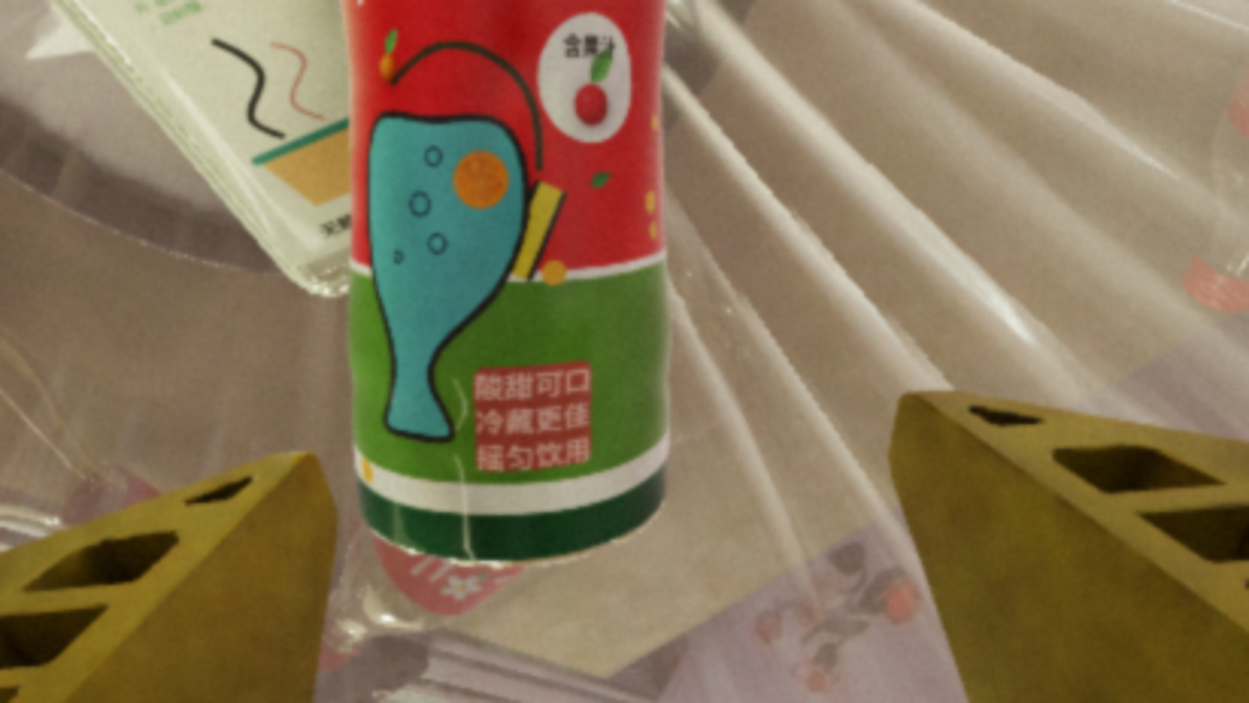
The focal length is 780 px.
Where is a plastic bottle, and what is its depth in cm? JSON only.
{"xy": [532, 186], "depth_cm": 11.7}
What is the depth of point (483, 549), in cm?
12.8
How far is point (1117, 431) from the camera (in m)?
0.078
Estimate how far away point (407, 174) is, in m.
0.120
